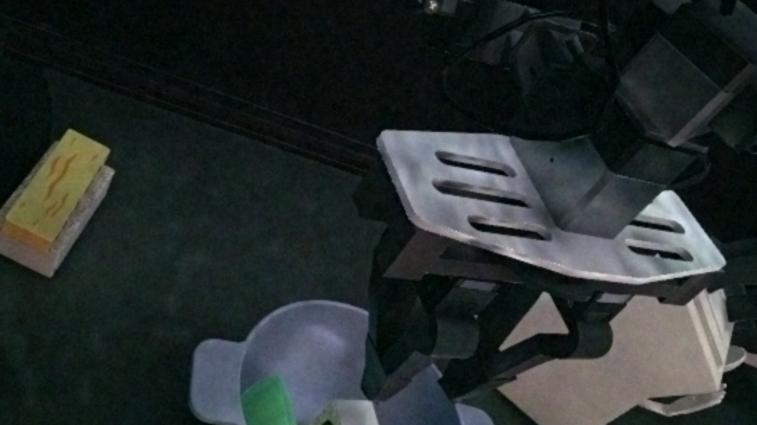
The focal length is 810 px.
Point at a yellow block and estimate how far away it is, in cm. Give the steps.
Pixel: (59, 174)
Endpoints: (13, 260), (92, 140)
Size in pixels = √((92 − 13)² + (260 − 140)²) = 144 px
Physical size ≈ 7.7 cm
Distance from the camera = focal length × physical size / size in pixels = 810 × 7.7 / 144 = 43.3 cm
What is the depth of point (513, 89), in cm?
55.7
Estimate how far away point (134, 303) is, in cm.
41.8
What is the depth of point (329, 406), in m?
0.387
